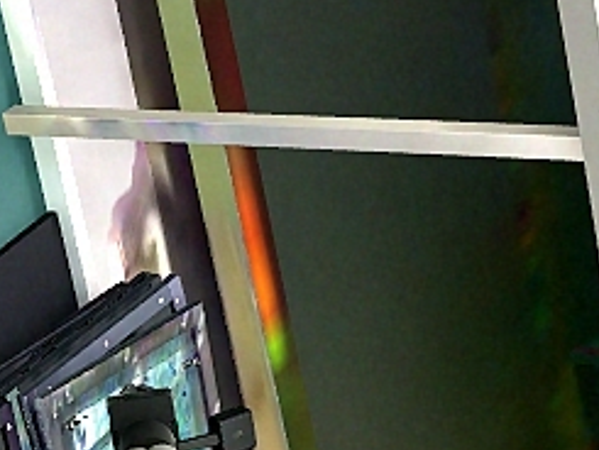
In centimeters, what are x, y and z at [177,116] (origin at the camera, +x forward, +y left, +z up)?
(367.5, 12.5, 11.1)

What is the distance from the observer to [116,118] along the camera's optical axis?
370.7 centimetres

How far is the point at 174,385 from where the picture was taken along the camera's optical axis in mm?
3842

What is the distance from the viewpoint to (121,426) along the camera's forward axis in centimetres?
360.6

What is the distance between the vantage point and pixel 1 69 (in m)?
3.79

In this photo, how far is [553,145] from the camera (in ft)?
11.25

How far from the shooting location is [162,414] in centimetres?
360.6

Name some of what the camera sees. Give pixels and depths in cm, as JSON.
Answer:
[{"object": "dark rectangular tray", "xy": [130, 319], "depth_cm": 379.5}]

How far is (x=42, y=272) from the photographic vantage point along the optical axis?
384.1cm

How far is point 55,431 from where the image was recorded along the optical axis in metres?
3.68
